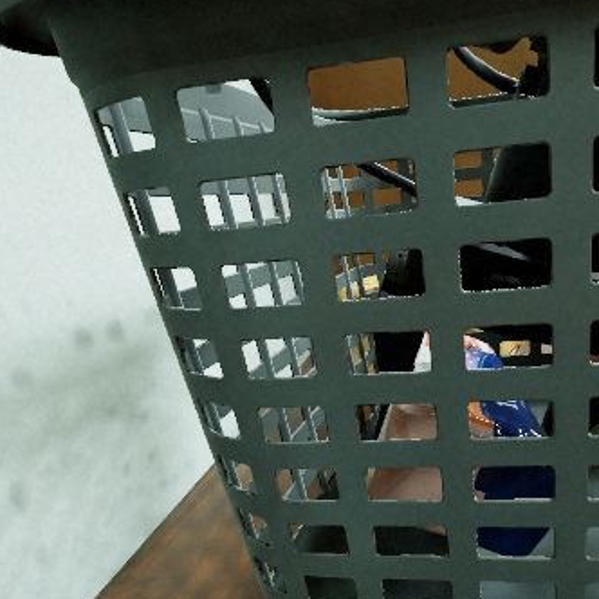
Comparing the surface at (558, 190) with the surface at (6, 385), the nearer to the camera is the surface at (558, 190).
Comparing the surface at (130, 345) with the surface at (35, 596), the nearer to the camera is the surface at (35, 596).
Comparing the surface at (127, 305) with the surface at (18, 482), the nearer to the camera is the surface at (18, 482).
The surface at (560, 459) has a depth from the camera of 17 centimeters.
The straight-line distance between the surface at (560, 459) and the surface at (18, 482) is 28 centimeters.
